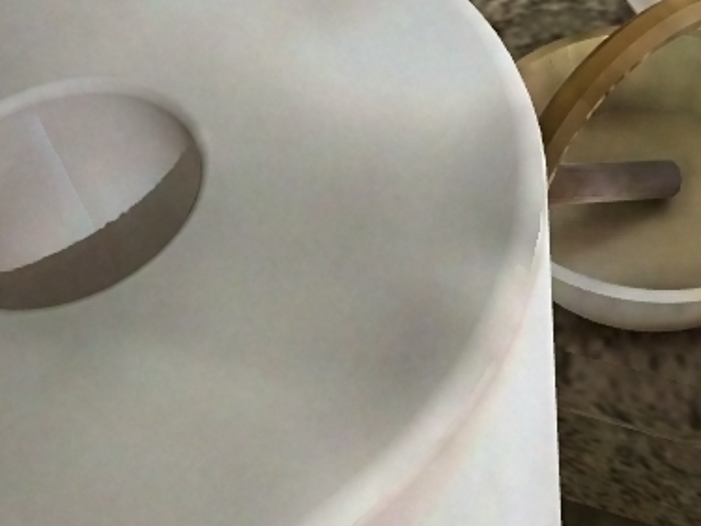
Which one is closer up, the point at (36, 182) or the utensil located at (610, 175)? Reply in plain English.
The point at (36, 182) is closer.
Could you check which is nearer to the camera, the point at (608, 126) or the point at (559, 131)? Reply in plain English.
Should be the point at (559, 131).
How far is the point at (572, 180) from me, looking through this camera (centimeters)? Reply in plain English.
It's 33.1 cm away.
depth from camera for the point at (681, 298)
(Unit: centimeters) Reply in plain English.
The depth is 30.4 cm.
